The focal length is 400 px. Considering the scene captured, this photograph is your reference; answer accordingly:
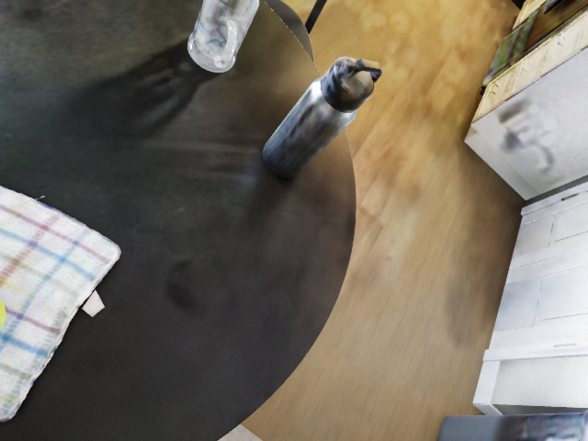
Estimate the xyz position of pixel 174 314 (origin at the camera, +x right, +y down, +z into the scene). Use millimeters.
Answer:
(-179, 141, 601)

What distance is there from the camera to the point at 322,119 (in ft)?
2.016

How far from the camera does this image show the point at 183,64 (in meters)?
0.765

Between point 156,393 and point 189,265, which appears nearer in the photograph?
point 156,393

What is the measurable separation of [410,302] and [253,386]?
1329 mm

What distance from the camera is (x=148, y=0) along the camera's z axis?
78.1cm

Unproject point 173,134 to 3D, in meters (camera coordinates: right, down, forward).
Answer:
(-0.212, -0.151, 0.704)

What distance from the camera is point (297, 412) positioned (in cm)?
140.3

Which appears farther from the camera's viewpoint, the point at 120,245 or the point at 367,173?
the point at 367,173

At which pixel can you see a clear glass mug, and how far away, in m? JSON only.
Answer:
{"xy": [215, 38], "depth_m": 0.718}

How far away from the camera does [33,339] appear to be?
0.509 m

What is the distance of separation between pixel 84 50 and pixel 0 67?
13.0 centimetres

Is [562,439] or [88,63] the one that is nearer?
[88,63]

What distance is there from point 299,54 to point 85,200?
0.573 m

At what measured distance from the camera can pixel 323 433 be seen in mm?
1421

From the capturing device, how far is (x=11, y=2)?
656mm

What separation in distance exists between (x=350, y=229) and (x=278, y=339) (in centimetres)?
27.0

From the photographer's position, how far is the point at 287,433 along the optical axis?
4.474ft

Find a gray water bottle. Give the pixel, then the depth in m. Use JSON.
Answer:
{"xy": [303, 122], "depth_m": 0.641}
